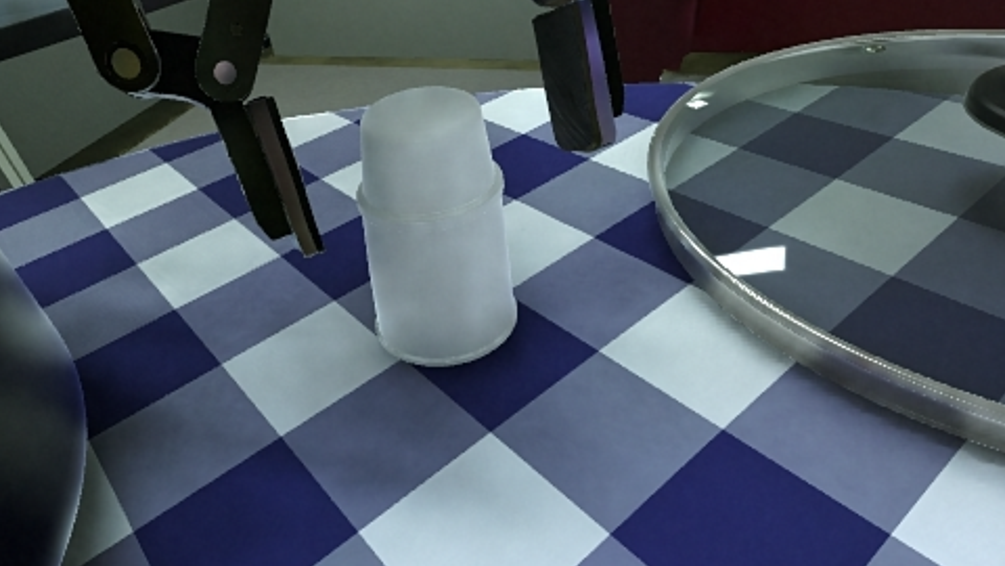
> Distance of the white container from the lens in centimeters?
17.7 cm
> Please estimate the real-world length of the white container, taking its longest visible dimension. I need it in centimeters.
7.7 cm
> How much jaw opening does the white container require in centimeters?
3.8 cm
